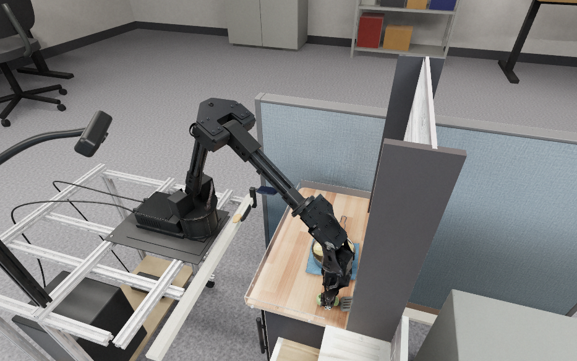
Please compare the spot at 258,110 and the spot at 279,273 and say which is nearer to the camera.
Pretty sure it's the spot at 279,273.
Please compare the spot at 142,142 and the spot at 316,209 and say which is nearer to the camera.
Pretty sure it's the spot at 316,209.
Please compare the spot at 78,301 and the spot at 352,257 and say which is nearer to the camera.
Pretty sure it's the spot at 352,257.
What distance separates the spot at 16,249 from the camera? No need to be exact.
Around 32 inches.
